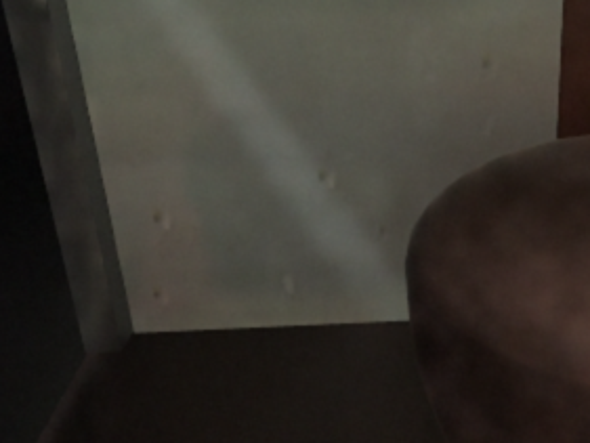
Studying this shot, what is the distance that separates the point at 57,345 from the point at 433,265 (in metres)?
0.481

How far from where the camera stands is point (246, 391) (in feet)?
1.531

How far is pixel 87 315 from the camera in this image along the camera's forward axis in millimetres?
508

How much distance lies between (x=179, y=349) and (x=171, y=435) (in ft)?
0.265

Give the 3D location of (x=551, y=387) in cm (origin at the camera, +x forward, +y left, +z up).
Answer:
(27.2, -9.5, -6.1)

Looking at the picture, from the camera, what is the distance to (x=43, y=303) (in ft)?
2.230

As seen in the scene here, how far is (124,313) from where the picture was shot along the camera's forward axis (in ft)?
1.719

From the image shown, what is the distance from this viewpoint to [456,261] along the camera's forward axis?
305 mm

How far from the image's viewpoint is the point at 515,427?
295 millimetres

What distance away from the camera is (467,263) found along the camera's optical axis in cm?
30.0

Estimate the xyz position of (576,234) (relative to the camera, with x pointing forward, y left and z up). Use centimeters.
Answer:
(27.9, -10.9, -0.5)

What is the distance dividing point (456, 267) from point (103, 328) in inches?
11.22

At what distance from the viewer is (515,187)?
1.030 ft

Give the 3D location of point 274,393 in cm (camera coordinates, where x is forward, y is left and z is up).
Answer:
(46.2, 1.0, -10.2)

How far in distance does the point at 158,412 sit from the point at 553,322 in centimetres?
26.8

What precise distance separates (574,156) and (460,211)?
58 mm

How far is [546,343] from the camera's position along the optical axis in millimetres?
268

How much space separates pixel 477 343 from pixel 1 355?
43.9 cm
